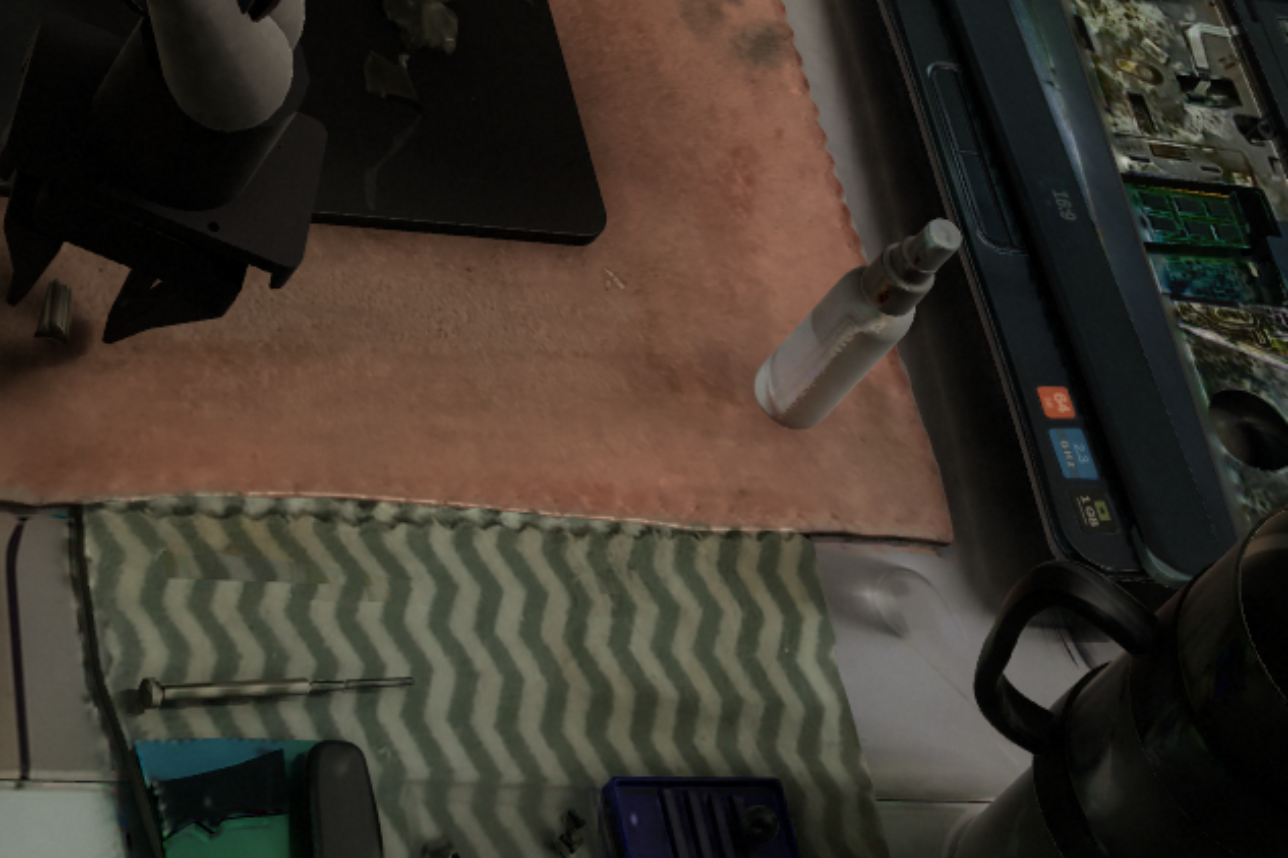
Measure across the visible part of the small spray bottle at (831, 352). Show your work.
Physical size ≈ 3.0 cm
Endpoints: (799, 323), (861, 380)
Apparent size = √((861 - 799)² + (380 - 323)²) = 84 px
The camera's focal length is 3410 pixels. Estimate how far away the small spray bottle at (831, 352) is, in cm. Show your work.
Depth = focal length × physical size / apparent size = 3410 × 3.0 / 84 = 121.8 cm
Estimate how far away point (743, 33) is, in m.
1.396
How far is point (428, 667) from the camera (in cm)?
115.2
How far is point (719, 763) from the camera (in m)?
1.176
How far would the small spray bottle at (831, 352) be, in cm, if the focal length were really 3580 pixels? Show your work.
Depth = focal length × physical size / apparent size = 3580 × 3.0 / 84 = 127.9 cm
